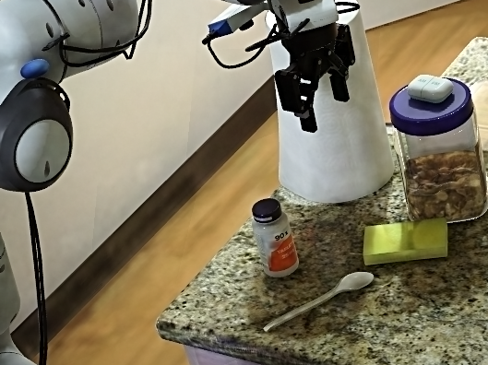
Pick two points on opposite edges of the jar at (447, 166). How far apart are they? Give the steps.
Actual size ≈ 11.6 cm
Opposite edges: (401, 175), (484, 159)
Size in pixels = √((484 - 401)² + (175 - 159)²) = 85 px
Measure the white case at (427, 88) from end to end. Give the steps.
Actual size ≈ 6.0 cm
Opposite edges: (408, 84), (450, 93)
Size in pixels = √((450 - 408)² + (93 - 84)²) = 43 px
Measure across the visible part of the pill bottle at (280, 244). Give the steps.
Actual size ≈ 4.9 cm
Opposite edges: (258, 250), (293, 241)
Size in pixels = √((293 - 258)² + (250 - 241)²) = 36 px
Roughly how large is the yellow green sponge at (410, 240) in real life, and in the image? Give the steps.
Actual size ≈ 11.5 cm
Opposite edges: (363, 246), (447, 237)
Size in pixels = √((447 - 363)² + (246 - 237)²) = 84 px
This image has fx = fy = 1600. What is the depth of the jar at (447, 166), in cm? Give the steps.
Distance from the camera = focal length × actual size / size in pixels = 1600 × 11.6 / 85 = 218.4 cm
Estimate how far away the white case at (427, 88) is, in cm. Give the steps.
Distance from the camera = focal length × actual size / size in pixels = 1600 × 6.0 / 43 = 223.3 cm
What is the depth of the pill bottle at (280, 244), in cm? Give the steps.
Distance from the camera = focal length × actual size / size in pixels = 1600 × 4.9 / 36 = 217.8 cm
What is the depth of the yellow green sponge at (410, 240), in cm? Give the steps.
Distance from the camera = focal length × actual size / size in pixels = 1600 × 11.5 / 84 = 219.0 cm
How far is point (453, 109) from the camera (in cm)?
214.7
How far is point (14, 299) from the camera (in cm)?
175.8
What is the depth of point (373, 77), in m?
2.27
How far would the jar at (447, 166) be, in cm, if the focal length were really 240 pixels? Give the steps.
Distance from the camera = focal length × actual size / size in pixels = 240 × 11.6 / 85 = 32.8 cm
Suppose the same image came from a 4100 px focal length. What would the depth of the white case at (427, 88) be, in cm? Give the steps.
Distance from the camera = focal length × actual size / size in pixels = 4100 × 6.0 / 43 = 572.1 cm
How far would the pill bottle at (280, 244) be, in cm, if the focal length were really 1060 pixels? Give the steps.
Distance from the camera = focal length × actual size / size in pixels = 1060 × 4.9 / 36 = 144.3 cm
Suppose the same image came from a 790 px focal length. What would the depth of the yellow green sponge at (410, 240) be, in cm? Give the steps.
Distance from the camera = focal length × actual size / size in pixels = 790 × 11.5 / 84 = 108.2 cm
